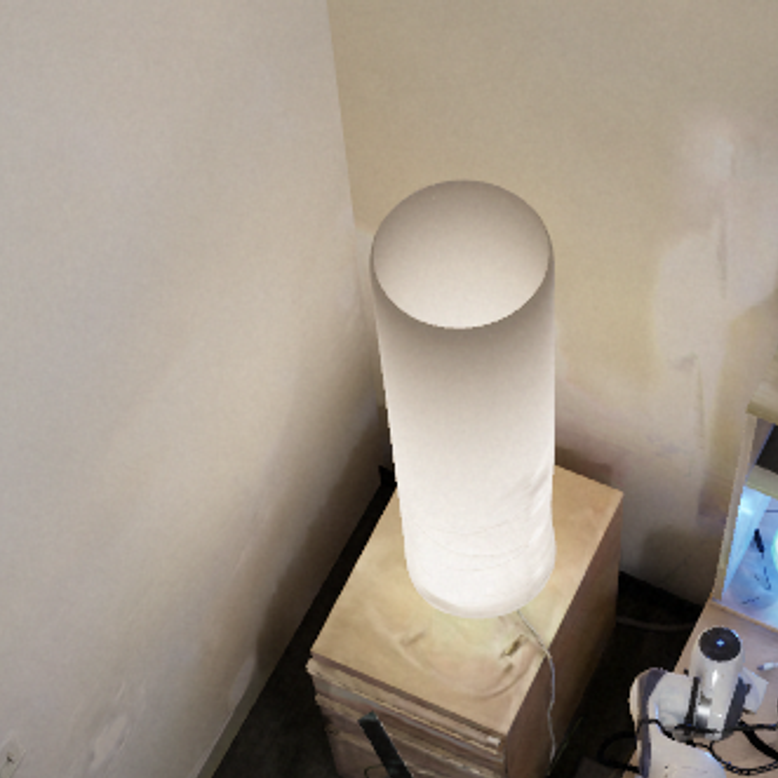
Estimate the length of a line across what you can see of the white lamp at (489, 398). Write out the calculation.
Real span ~ 26.2 cm
Edge pixels: (386, 398), (554, 398)
Span in pixels = 554 - 386 = 168 px
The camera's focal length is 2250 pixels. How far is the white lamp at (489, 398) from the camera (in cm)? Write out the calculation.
Distance from the camera = focal length * real span / span in pixels = 2250 * 26.2 / 168 = 350.9 cm
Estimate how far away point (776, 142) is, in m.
3.36
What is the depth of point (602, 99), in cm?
348.6
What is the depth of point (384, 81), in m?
3.75
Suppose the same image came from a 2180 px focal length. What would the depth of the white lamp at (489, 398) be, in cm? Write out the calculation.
Distance from the camera = focal length * real span / span in pixels = 2180 * 26.2 / 168 = 340.0 cm
